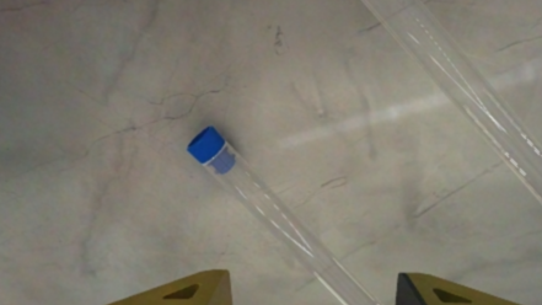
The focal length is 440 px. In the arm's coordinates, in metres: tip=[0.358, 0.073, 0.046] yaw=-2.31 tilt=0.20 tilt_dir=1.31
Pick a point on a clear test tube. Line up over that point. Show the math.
Clear test tube: at (248, 191)
Going straight down, the gripper lands at: (353, 89)
Gap right in the picture ≈ -0.045 m
Gap up in the picture ≈ -0.047 m
Picture right, in the arm's axes = (cos(yaw), sin(yaw)) = (cos(-2.31), sin(-2.31)) = (-0.674, -0.739)
Picture up, in the arm's axes = (-sin(yaw), cos(yaw)) = (0.739, -0.674)
Move = gap right · picture right + gap up · picture up = -0.045 · (-0.674, -0.739) + (-0.047) · (0.739, -0.674) = (-0.004, 0.065) m
New position = tip + move = (0.358, 0.073) + (-0.004, 0.065) = (0.354, 0.138) m
Length of the move = √((-0.004)² + 0.065²) = 0.065 m
Lined up already (within 0.02 m)? 0.065 ≥ 0.02, so no
